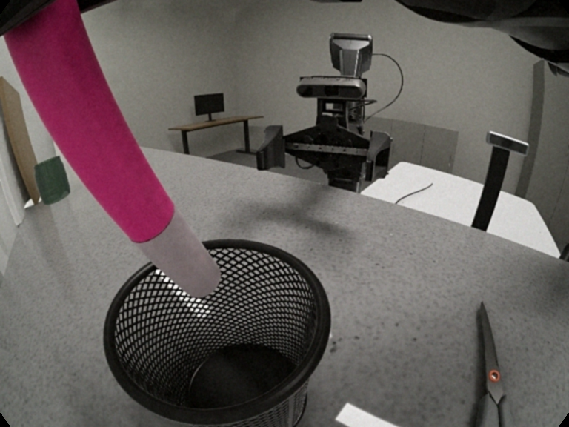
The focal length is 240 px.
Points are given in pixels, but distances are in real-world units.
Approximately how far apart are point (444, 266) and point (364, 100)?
0.228 m

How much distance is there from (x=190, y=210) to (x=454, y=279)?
1.303 ft

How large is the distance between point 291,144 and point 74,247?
37.4 centimetres

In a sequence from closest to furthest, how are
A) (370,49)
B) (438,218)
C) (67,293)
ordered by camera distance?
(67,293) → (438,218) → (370,49)

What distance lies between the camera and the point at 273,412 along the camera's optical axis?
65 millimetres

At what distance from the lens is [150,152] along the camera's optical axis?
912 mm

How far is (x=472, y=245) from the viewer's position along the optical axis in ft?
0.867

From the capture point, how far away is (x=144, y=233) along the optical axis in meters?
0.050

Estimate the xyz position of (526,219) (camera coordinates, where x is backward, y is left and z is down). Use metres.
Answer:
(-0.518, -0.827, 0.022)

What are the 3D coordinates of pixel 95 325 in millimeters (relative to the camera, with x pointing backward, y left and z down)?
(-164, 185, 110)

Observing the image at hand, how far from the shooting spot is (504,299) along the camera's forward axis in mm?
171

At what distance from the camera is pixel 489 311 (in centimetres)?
16.4

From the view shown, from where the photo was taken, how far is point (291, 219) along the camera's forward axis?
0.350m

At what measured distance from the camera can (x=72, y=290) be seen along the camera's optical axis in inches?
7.86

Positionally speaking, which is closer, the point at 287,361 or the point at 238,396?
the point at 238,396

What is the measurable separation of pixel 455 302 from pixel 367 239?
0.458ft
